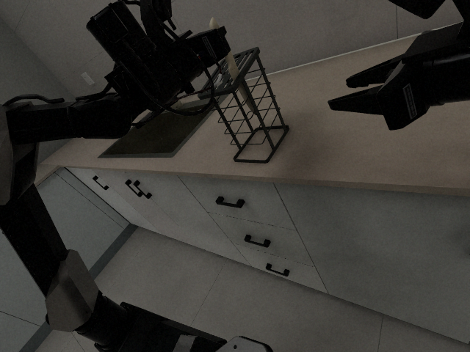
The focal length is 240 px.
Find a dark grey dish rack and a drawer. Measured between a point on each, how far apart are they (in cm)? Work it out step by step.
Dark grey dish rack: at (225, 75), depth ≈ 50.9 cm
Drawer: at (289, 269), depth ≈ 94.5 cm
Difference in the image plane ≈ 63.9 cm
Depth difference = 94.5 − 50.9 = 43.6 cm
Straight-line distance = √(difference in the image plane² + depth difference²) = √(63.9² + 43.6²) = 77.4 cm
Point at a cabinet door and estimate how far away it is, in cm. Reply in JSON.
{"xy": [189, 213], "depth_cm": 104.3}
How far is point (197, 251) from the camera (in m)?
1.56
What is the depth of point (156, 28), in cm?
32.5
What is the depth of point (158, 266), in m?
1.62
